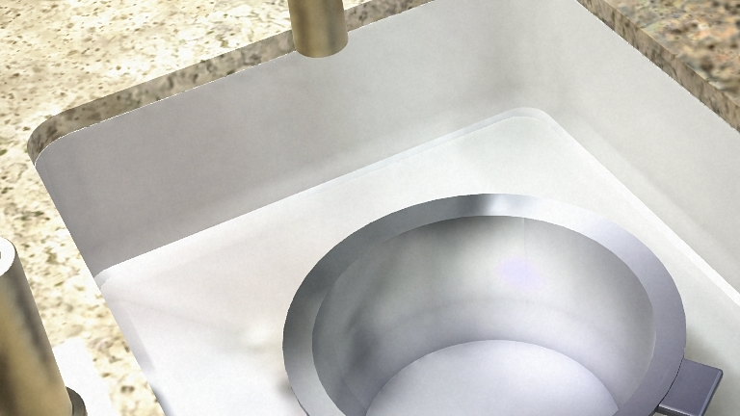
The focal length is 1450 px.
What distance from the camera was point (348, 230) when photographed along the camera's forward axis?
1088 millimetres

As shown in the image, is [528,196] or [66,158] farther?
[66,158]

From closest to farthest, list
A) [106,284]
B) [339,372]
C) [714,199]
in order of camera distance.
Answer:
[339,372]
[714,199]
[106,284]

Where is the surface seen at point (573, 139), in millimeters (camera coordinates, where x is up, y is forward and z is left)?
(54, 1132, -159)

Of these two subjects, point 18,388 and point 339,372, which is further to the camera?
point 339,372

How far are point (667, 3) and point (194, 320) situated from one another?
0.402 metres

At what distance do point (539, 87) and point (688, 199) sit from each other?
7.55 inches

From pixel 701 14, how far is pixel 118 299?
0.462 meters

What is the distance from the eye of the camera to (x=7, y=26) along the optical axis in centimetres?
108.8

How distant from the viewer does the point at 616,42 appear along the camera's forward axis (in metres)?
1.030

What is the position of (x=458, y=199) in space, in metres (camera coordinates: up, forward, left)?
(0.005, 0.940, -0.057)

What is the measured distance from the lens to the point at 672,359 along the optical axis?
81.5 centimetres

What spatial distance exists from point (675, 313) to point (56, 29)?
0.512 m

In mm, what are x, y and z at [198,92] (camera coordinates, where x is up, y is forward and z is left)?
(82, 1035, 123)

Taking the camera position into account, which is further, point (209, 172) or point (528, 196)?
point (209, 172)

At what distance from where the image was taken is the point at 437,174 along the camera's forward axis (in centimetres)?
112.7

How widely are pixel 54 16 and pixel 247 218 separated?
21.0 cm

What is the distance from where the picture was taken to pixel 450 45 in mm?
1116

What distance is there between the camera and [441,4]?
3.577ft

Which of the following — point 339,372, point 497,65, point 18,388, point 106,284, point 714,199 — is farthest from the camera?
point 497,65

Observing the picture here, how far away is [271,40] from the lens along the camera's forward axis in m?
1.040

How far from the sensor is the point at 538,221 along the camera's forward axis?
3.025ft

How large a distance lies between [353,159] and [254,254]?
114 mm
